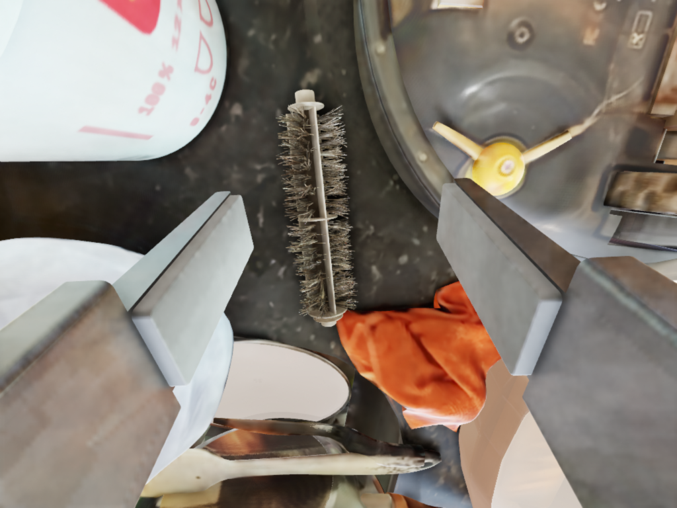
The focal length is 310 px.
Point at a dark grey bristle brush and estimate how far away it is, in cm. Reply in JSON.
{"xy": [322, 250], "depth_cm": 22.8}
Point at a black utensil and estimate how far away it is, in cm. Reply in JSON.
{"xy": [405, 452], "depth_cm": 28.0}
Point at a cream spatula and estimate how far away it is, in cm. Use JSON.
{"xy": [206, 470], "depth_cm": 25.5}
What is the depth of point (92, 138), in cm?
14.9
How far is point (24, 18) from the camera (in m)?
0.086
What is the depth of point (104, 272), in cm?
16.5
